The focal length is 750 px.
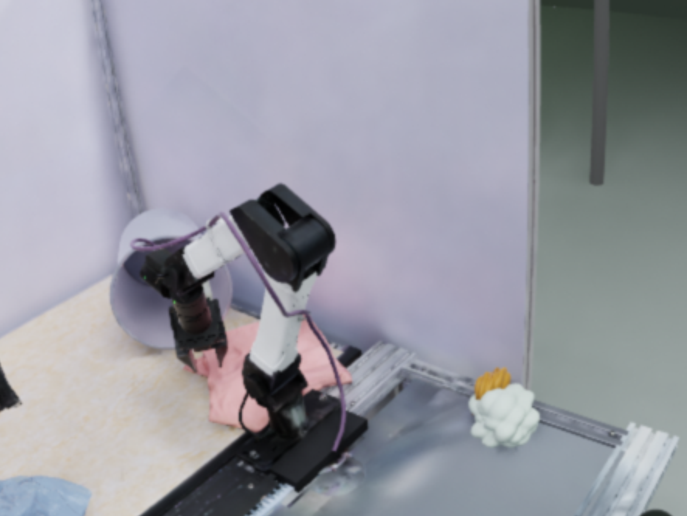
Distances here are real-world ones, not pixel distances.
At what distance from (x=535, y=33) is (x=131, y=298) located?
1.02m

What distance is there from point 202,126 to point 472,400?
0.80m

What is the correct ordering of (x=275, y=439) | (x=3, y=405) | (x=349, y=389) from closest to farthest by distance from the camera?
1. (x=3, y=405)
2. (x=275, y=439)
3. (x=349, y=389)

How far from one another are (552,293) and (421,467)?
6.454ft

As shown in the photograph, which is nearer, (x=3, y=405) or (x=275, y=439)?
(x=3, y=405)

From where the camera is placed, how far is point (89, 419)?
1317 millimetres

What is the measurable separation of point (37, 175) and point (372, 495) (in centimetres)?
104.3

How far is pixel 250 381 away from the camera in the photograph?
1148 mm

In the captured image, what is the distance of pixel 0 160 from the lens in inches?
59.39

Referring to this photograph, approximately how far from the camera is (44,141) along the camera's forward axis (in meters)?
1.59

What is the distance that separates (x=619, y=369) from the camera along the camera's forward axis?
2.47 metres

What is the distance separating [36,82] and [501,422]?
3.938 feet

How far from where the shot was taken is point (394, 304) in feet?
4.57

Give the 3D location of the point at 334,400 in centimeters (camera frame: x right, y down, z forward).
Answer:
(-1.7, 24.6, 127.0)

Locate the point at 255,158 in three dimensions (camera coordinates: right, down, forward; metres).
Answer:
(-0.177, -0.197, 1.473)

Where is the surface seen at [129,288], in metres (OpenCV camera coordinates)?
(-0.480, 0.070, 1.624)

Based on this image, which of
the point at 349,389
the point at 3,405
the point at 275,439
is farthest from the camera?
the point at 349,389

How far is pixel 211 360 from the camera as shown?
4.620 ft

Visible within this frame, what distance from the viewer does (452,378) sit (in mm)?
1346

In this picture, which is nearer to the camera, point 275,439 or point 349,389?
point 275,439

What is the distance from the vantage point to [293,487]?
112.1cm

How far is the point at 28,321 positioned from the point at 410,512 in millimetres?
1051
